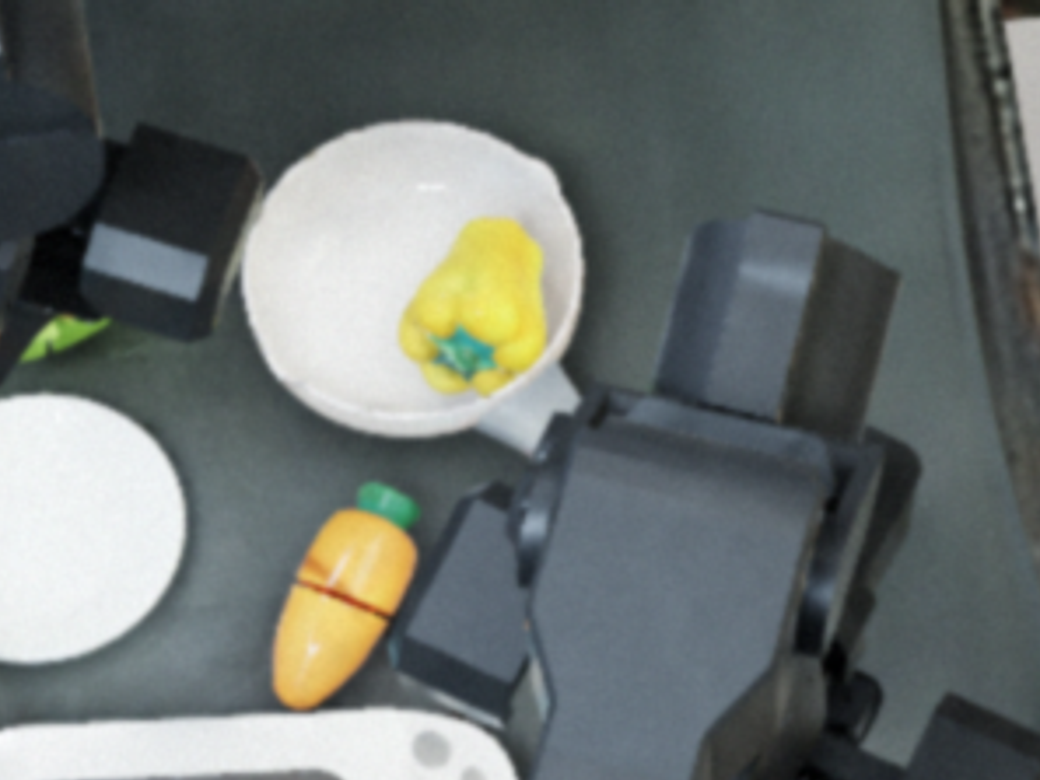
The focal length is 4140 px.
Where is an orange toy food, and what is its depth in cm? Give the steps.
Position in the image: (302, 680)
Endpoints: (298, 709), (341, 602)
Apparent size = sqrt((341 - 298)^2 + (709 - 602)^2) = 115 px
True size: about 3.9 cm
Distance = focal length * true size / apparent size = 4140 * 3.9 / 115 = 140.4 cm
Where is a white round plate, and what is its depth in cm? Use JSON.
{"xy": [40, 557], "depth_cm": 142.8}
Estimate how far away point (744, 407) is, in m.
1.04
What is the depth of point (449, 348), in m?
1.43
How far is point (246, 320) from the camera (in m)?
1.47
